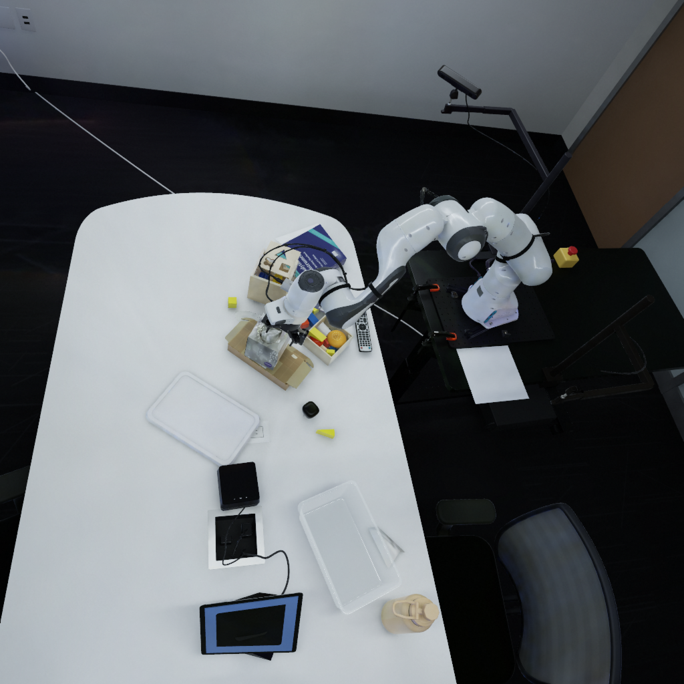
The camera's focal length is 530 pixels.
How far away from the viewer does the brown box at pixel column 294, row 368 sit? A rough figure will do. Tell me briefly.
It's 1.8 m away.

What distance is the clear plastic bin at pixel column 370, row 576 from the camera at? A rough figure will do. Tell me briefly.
Depth: 1.6 m.

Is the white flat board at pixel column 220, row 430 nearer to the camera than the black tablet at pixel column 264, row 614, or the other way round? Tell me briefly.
The nearer one is the black tablet.

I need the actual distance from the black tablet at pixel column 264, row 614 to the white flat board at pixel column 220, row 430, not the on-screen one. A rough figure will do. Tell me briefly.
0.6 m or so.

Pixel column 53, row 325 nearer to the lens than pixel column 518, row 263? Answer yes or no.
no

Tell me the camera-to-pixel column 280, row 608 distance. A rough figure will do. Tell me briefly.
That's 1.4 m.

